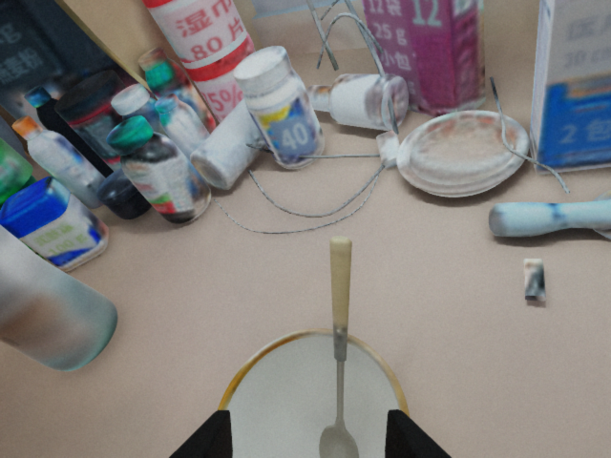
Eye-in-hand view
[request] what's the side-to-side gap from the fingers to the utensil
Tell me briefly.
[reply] Something like 0.5 in right.
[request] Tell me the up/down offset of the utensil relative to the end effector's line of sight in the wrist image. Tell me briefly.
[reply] Approximately 0.6 in up.
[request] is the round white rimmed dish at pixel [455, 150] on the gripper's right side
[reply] yep
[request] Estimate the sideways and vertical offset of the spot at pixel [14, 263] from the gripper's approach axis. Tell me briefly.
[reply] Move 8.3 in left and 1.2 in down.
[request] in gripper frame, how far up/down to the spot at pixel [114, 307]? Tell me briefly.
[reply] The gripper should go 3.9 in down.
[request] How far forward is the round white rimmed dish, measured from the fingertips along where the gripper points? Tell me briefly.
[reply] 10.1 in forward.
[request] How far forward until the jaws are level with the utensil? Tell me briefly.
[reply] About 3.2 in.
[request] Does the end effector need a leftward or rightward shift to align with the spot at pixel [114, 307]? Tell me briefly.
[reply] I'm going with left.
